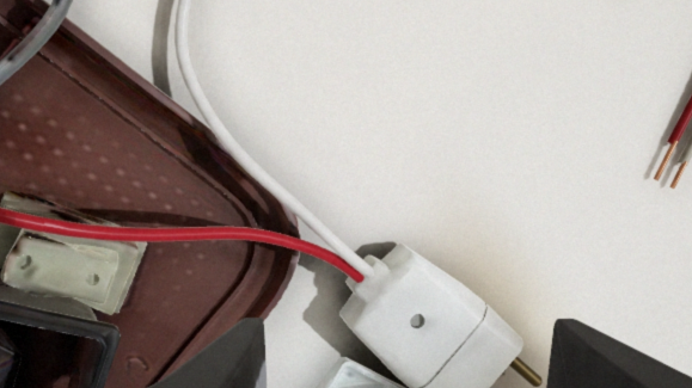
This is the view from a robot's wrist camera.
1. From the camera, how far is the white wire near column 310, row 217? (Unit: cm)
25.1
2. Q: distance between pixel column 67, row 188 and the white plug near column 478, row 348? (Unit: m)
0.129
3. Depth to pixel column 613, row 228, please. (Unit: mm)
305
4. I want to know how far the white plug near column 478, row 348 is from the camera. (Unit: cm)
27.8
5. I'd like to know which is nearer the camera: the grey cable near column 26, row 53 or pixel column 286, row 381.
grey cable near column 26, row 53
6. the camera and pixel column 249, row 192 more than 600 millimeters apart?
no
